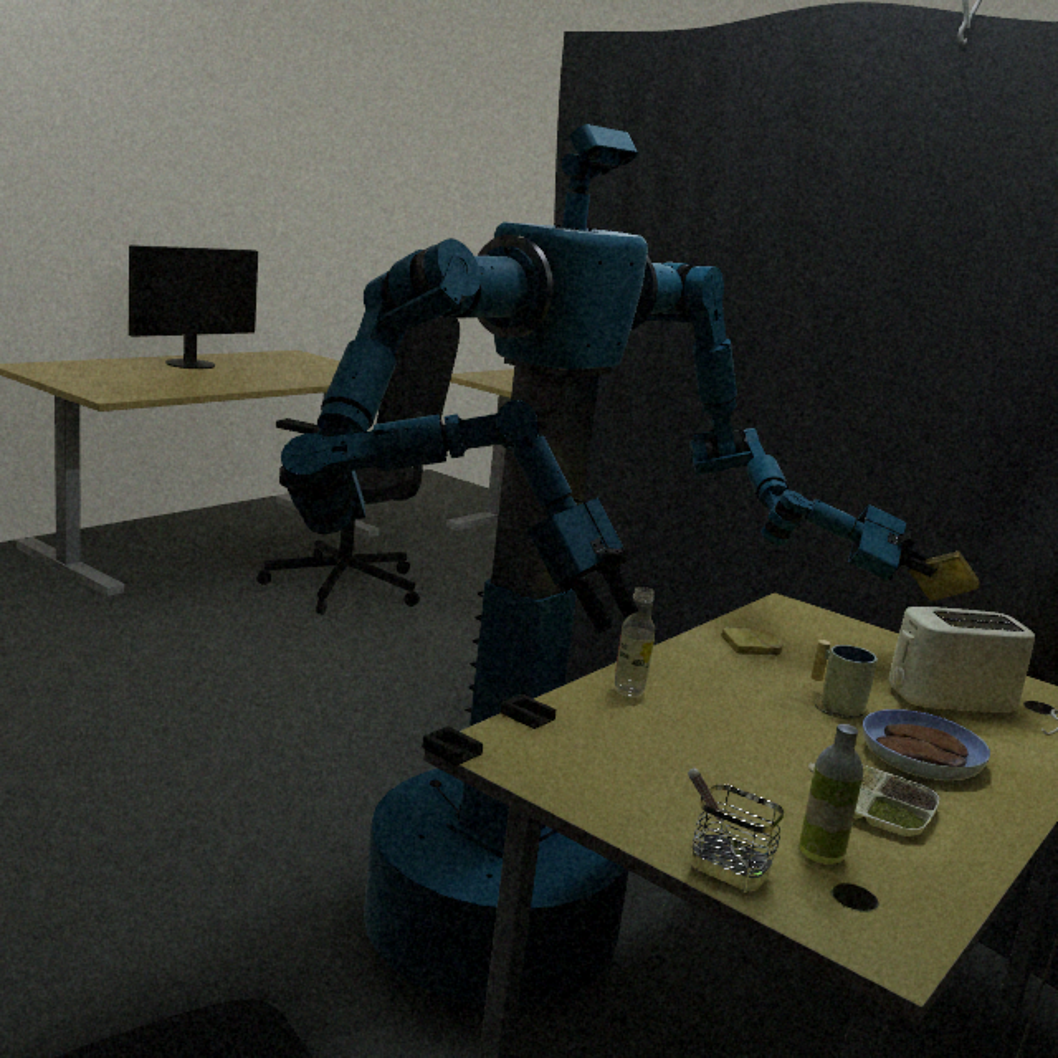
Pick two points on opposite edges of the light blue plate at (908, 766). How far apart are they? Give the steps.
True size: about 21.3 cm
Opposite edges: (862, 729), (988, 761)
Size in the image = sqrt((988 - 862)^2 + (761 - 729)^2) = 130 px
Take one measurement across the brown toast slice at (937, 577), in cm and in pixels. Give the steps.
True size: about 10.8 cm
Opposite edges: (918, 583), (971, 568)
Size in the image = sqrt((971 - 918)^2 + (583 - 568)^2) = 55 px
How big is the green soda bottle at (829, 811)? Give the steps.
True size: about 17.0 cm
Opposite edges: (818, 862), (844, 747)
Size in the image = sqrt((844 - 818)^2 + (862 - 747)^2) = 118 px
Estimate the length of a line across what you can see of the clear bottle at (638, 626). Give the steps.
True size: about 20.0 cm
Opposite edges: (628, 697), (645, 587)
Size in the image = sqrt((645 - 628)^2 + (697 - 587)^2) = 111 px
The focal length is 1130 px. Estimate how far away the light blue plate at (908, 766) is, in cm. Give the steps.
Depth = focal length * true size / size in the image = 1130 * 21.3 / 130 = 185.1 cm
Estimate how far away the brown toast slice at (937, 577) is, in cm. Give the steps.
Depth = focal length * true size / size in the image = 1130 * 10.8 / 55 = 221.9 cm
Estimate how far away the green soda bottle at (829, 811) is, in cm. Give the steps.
Depth = focal length * true size / size in the image = 1130 * 17.0 / 118 = 162.8 cm
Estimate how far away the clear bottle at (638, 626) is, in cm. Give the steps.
Depth = focal length * true size / size in the image = 1130 * 20.0 / 111 = 203.6 cm
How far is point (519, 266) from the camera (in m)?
1.923
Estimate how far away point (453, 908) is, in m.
2.178
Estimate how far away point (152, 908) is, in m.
2.473
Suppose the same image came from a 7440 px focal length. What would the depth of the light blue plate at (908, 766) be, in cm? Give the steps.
Depth = focal length * true size / size in the image = 7440 * 21.3 / 130 = 1219.0 cm
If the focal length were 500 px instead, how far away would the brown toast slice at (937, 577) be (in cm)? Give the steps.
Depth = focal length * true size / size in the image = 500 * 10.8 / 55 = 98.2 cm
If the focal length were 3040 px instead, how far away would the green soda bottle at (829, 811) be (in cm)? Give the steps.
Depth = focal length * true size / size in the image = 3040 * 17.0 / 118 = 438.0 cm
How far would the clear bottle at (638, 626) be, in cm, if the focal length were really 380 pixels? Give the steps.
Depth = focal length * true size / size in the image = 380 * 20.0 / 111 = 68.5 cm
